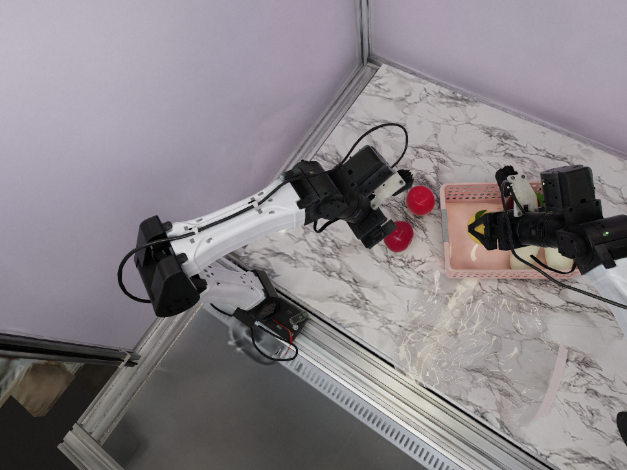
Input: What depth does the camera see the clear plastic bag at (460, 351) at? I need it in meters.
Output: roughly 0.801 metres
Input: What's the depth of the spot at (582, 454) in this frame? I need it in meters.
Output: roughly 0.705 metres
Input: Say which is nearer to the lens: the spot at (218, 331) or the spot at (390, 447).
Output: the spot at (390, 447)
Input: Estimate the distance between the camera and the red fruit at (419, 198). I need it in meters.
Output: roughly 0.886 metres
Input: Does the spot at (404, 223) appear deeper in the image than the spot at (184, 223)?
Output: yep
